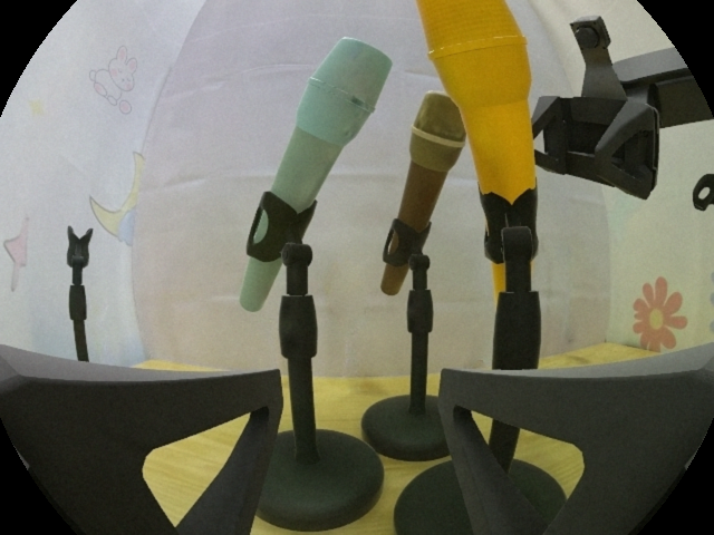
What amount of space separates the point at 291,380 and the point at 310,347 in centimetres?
2.6

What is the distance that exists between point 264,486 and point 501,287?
199 millimetres

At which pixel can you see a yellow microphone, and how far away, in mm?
(468, 59), 73 mm

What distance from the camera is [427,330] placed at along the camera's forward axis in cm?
22.3

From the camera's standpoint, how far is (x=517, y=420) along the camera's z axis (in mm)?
36

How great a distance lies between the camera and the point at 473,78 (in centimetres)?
7.8

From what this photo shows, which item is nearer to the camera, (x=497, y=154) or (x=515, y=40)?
(x=515, y=40)

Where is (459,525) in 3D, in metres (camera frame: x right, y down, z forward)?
(0.052, 0.132, 0.083)

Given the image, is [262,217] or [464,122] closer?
[464,122]

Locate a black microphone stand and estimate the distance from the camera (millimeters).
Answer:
[510, 246], 102 millimeters

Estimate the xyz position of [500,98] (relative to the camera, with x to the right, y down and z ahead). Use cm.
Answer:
(5.7, -6.7, 8.0)

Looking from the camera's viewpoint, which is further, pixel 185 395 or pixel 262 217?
pixel 262 217

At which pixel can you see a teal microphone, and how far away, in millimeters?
[355,69], 112 millimeters

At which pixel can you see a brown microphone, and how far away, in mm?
(443, 145), 174 mm

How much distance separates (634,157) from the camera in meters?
0.095

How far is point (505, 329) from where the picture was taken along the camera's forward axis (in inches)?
3.94

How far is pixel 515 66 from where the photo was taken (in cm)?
6.9

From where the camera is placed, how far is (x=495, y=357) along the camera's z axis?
104 mm

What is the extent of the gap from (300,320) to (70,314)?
0.281 m

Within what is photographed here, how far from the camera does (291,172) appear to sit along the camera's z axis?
0.149 m

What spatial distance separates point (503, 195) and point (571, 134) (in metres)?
0.153
